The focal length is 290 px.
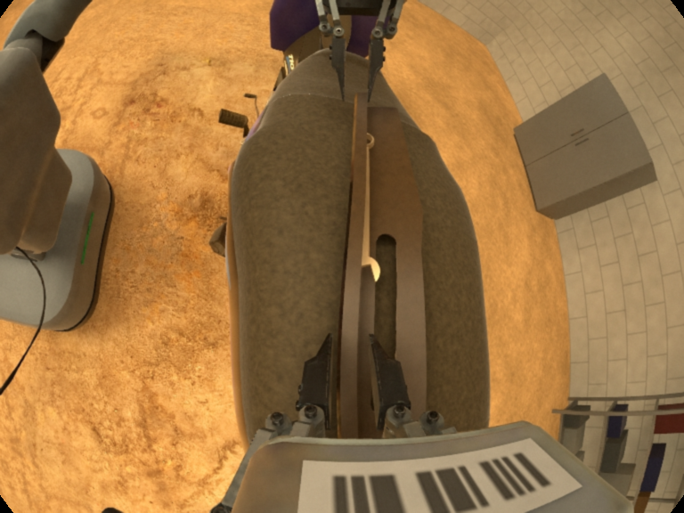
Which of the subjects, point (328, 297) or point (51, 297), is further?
point (51, 297)

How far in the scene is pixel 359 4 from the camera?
18.1 centimetres

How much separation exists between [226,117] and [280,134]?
67.3 cm

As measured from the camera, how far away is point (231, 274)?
0.916 ft

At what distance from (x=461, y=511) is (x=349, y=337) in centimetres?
15.8

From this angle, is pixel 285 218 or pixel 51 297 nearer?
pixel 285 218

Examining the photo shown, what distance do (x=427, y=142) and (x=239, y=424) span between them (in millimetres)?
409

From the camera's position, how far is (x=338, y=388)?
0.530 ft

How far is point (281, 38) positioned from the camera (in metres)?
0.776

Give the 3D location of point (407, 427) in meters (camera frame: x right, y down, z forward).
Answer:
(0.023, 0.059, 0.086)

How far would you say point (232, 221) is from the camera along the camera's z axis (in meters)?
0.278

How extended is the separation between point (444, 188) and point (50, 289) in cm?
94.7

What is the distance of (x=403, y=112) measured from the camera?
411 millimetres

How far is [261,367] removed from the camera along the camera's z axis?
18.8 centimetres

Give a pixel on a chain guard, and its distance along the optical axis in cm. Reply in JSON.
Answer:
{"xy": [400, 193], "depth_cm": 23.1}

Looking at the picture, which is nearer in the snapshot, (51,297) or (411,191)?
(411,191)

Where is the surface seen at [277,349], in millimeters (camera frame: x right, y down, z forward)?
(-45, 64, 188)

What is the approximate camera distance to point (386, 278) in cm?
22.2
